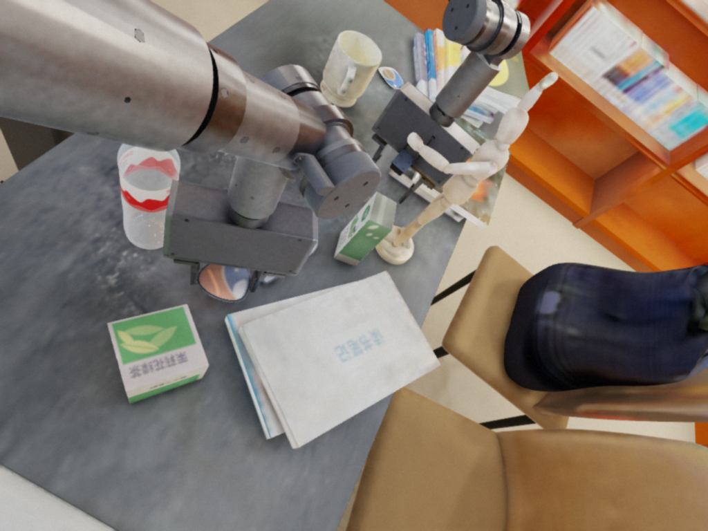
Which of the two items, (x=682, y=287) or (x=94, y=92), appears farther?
(x=682, y=287)

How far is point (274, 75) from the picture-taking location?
11.73 inches

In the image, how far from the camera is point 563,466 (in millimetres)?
866

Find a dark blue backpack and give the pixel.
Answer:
[572, 302]

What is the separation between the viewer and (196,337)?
48.5 cm

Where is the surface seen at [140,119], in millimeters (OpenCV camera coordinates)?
(-84, -57, 167)

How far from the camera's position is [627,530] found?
29.46 inches

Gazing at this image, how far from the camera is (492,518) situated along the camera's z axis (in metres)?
0.904

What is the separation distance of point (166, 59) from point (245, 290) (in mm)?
426

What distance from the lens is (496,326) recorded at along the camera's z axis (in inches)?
44.60

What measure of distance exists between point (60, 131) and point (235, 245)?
51.5 cm

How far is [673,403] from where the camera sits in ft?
2.843

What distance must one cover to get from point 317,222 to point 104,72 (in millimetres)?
324

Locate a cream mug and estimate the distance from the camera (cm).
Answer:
[357,50], 82.2 cm

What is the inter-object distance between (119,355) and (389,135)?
0.496 meters

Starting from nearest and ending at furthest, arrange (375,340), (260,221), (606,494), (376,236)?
(260,221)
(375,340)
(376,236)
(606,494)

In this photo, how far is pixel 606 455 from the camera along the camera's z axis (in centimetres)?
81.2

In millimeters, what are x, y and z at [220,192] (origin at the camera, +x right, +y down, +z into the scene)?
(-136, -75, 434)

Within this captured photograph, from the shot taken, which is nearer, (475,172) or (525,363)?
(475,172)
